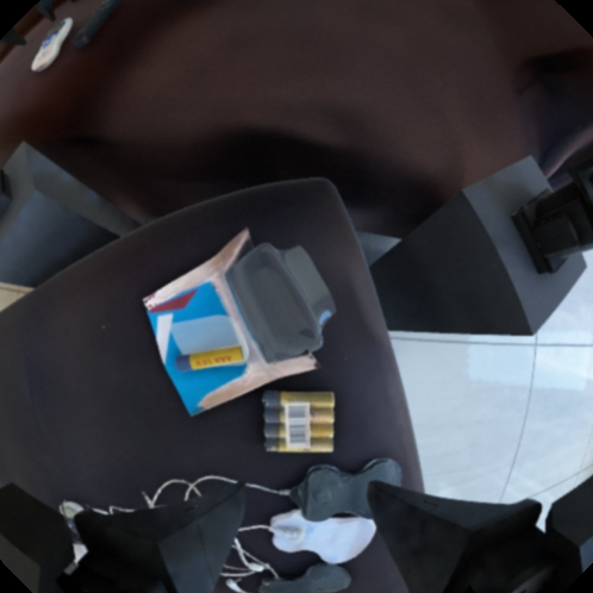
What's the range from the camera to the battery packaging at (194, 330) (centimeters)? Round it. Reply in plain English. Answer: Roughly 16 cm.
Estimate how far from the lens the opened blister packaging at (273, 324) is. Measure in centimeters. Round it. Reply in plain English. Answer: 14 cm or so.
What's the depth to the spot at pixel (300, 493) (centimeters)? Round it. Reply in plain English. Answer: It's 15 cm away.
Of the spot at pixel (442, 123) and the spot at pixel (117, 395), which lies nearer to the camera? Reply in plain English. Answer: The spot at pixel (117, 395) is closer to the camera.
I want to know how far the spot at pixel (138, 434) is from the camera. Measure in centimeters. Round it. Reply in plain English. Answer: Its depth is about 16 cm.
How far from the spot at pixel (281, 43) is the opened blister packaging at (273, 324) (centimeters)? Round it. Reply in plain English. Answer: About 38 cm, straight-line.
